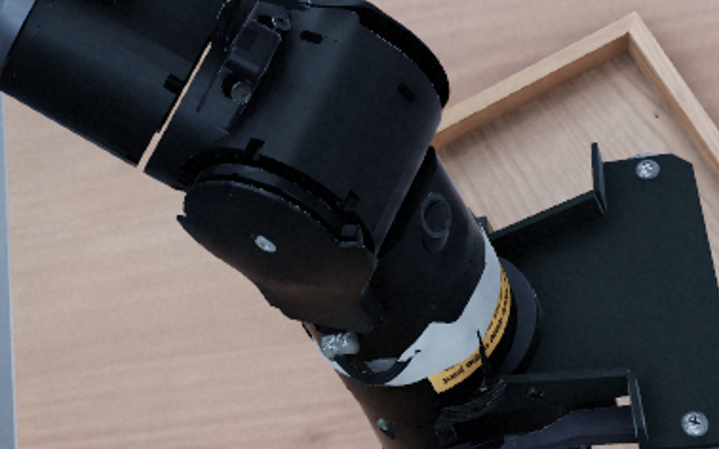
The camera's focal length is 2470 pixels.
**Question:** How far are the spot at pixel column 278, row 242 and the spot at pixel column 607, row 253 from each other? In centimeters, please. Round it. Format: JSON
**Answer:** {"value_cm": 13}

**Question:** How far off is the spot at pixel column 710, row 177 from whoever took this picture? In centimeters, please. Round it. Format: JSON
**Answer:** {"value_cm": 102}

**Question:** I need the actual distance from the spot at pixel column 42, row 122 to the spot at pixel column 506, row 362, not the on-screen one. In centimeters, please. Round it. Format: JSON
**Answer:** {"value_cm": 41}

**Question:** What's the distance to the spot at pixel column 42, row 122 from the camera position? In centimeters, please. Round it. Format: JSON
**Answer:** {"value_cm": 107}

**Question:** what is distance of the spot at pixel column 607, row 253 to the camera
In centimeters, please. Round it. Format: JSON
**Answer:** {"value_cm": 73}

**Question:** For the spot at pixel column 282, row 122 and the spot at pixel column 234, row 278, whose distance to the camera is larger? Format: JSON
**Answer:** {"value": "spot at pixel column 234, row 278"}

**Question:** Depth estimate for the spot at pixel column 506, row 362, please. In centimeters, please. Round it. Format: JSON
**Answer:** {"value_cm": 71}

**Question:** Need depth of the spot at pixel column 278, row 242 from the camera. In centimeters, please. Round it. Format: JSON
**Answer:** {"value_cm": 64}

